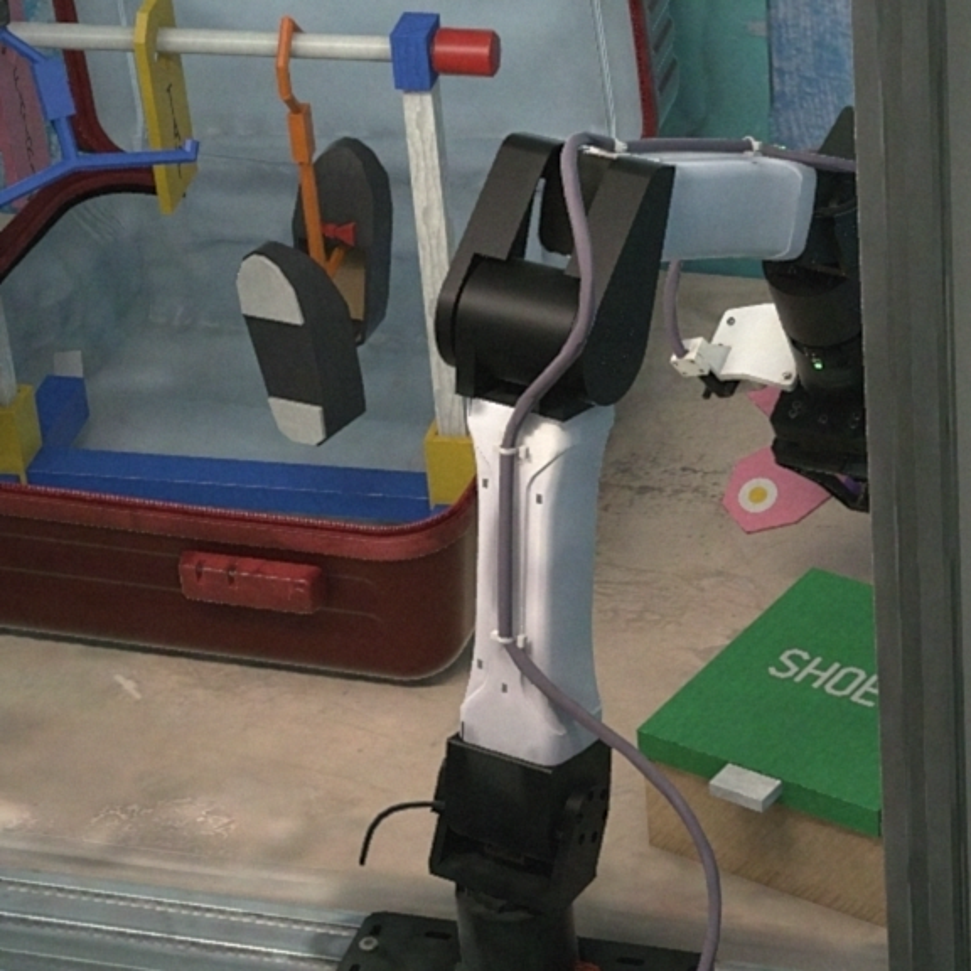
Q: Let me know whether the shoe at pixel (316, 348) exceeds 0.03 m in width.
A: Yes
Q: The shoe at pixel (316, 348), length end to end?
A: About 0.13 m
Q: How far back from the lens is the shoe at pixel (316, 348)?
A: About 2.43 m
Q: Give me the direct distance from the orange hanger at pixel (304, 120) to the rail at pixel (484, 61).
A: About 0.13 m
